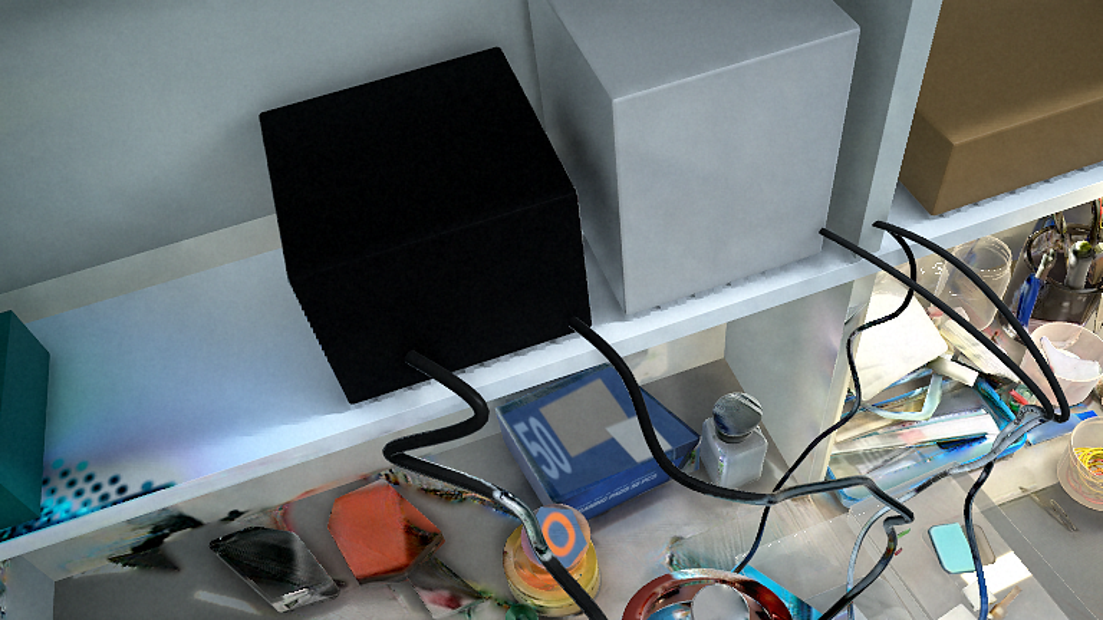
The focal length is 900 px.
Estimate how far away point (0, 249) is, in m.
0.554
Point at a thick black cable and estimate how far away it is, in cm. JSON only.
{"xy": [754, 498], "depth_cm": 47.0}
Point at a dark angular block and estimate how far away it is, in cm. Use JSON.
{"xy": [282, 586], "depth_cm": 75.0}
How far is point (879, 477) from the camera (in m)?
0.778
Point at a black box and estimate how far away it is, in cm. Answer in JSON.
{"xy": [474, 237], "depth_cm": 45.2}
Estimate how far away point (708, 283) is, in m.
0.539
